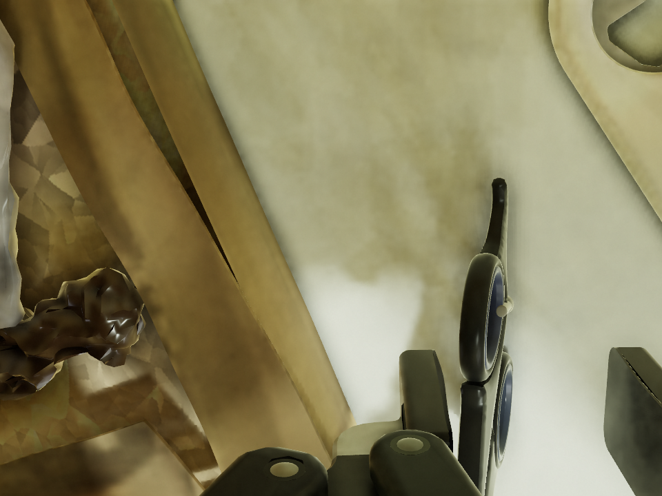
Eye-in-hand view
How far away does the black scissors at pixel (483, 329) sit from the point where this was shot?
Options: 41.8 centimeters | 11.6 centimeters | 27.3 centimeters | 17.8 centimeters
17.8 centimeters

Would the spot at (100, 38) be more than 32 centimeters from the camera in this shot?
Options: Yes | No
No

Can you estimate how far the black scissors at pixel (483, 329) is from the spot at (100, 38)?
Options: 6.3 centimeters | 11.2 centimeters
11.2 centimeters

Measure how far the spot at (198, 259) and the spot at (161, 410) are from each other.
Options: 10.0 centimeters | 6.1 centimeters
6.1 centimeters

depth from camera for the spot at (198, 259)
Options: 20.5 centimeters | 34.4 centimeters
20.5 centimeters

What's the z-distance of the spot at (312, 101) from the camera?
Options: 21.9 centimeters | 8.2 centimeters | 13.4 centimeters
21.9 centimeters

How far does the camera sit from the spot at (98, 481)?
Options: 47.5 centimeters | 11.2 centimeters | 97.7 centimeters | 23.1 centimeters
23.1 centimeters

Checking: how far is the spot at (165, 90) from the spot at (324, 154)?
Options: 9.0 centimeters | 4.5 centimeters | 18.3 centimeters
4.5 centimeters

